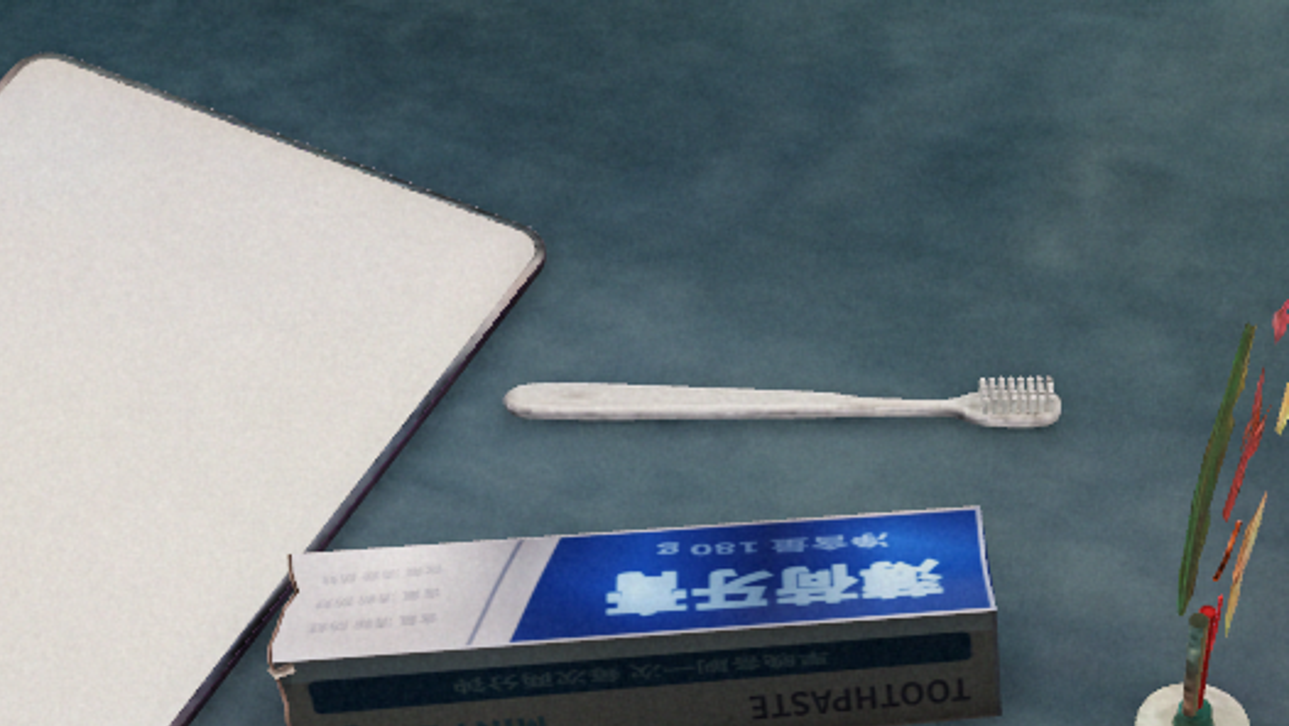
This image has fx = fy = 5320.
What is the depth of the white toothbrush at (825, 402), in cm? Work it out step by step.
Real span ~ 19.5 cm
Opposite edges: (502, 402), (1061, 402)
Apparent span = 1061 - 502 = 559 px
Distance from the camera = focal length * real span / apparent span = 5320 * 19.5 / 559 = 185.6 cm
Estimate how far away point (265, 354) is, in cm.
187.9
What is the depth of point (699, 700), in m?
1.75
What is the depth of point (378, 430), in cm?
185.3
